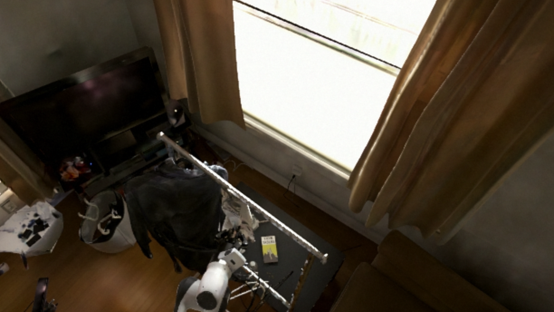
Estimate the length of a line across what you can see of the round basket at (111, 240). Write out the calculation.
True size ≈ 47.8 cm
Edge pixels: (95, 194), (111, 252)
Apparent size = √((111 − 95)² + (252 − 194)²) = 60 px
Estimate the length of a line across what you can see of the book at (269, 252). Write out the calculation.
True size ≈ 17.3 cm
Edge pixels: (268, 236), (271, 262)
Apparent size = √((271 − 268)² + (262 − 236)²) = 26 px
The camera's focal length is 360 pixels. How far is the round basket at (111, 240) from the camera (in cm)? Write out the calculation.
Distance from the camera = focal length × true size / apparent size = 360 × 47.8 / 60 = 286.8 cm
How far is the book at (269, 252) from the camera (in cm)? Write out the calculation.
Distance from the camera = focal length × true size / apparent size = 360 × 17.3 / 26 = 239.5 cm
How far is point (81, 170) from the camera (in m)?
2.559
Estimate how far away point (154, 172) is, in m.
1.491
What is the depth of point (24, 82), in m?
2.359
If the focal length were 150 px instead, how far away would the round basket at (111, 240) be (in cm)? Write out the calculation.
Distance from the camera = focal length × true size / apparent size = 150 × 47.8 / 60 = 119.5 cm
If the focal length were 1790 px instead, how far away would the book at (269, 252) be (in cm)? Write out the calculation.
Distance from the camera = focal length × true size / apparent size = 1790 × 17.3 / 26 = 1191.0 cm
